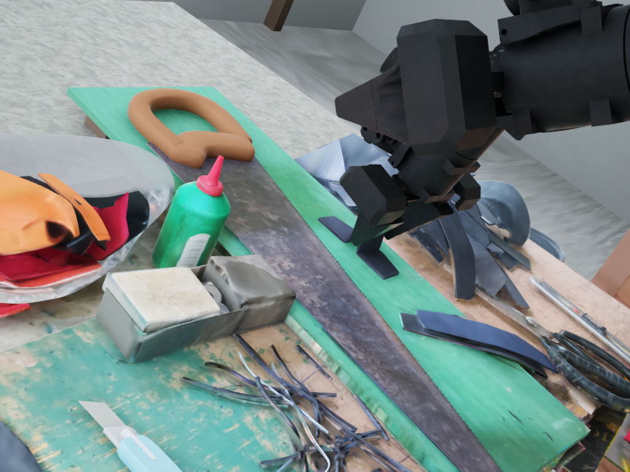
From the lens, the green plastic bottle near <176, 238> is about thirty-two inches away.
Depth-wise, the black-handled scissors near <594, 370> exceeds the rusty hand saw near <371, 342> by five inches.
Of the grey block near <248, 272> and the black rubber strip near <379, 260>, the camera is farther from the black rubber strip.
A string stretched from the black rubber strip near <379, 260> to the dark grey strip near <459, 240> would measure four inches.
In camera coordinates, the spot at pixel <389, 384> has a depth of thirty inches.
